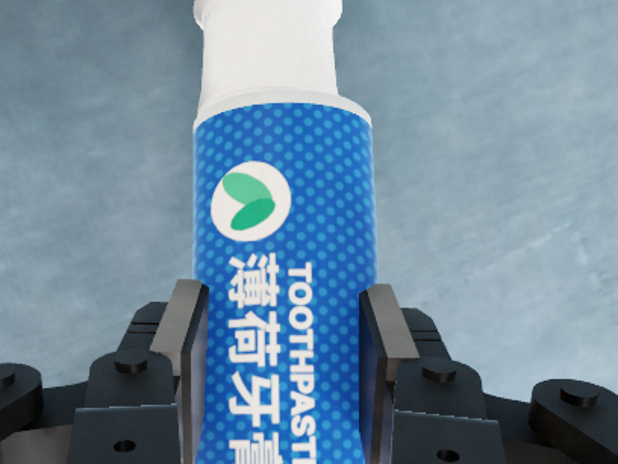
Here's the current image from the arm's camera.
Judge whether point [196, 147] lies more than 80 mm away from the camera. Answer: yes
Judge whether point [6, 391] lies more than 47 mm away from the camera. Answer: yes
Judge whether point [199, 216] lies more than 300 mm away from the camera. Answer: no
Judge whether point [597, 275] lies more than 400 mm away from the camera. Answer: no
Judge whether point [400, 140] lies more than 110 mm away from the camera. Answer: yes
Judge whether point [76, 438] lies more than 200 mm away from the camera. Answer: no
